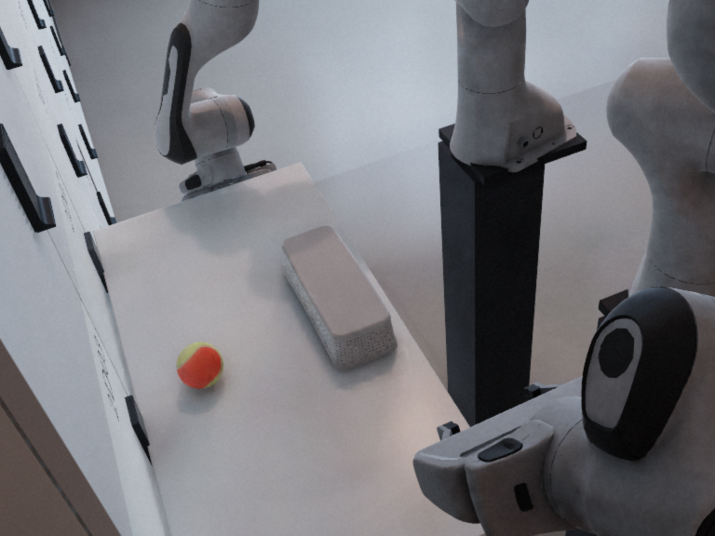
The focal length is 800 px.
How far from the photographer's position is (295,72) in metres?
3.249

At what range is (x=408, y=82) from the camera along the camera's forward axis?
3099 millimetres

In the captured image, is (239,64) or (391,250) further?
(239,64)

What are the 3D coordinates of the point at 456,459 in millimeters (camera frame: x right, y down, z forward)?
(76, 148, 626)

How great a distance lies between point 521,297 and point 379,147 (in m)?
1.270

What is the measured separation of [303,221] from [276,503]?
53.8 centimetres

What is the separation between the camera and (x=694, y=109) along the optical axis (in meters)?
0.853

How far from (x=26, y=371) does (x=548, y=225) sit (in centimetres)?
206.0

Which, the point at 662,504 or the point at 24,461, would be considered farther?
the point at 24,461

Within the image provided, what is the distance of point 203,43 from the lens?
128.5cm

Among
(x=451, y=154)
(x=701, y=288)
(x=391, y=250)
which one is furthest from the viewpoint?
(x=391, y=250)

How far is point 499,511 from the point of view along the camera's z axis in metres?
0.581

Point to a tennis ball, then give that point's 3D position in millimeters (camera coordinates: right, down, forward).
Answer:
(201, 367), at (-213, 135, 1091)

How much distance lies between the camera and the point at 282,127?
2.970 metres

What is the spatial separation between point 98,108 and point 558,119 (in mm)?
2306

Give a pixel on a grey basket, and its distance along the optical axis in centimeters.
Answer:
[323,298], 115.0 centimeters

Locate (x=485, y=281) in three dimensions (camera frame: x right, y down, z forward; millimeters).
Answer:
(250, 26, 1588)

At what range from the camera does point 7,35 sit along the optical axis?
1.252m

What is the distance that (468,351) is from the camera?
1759 mm
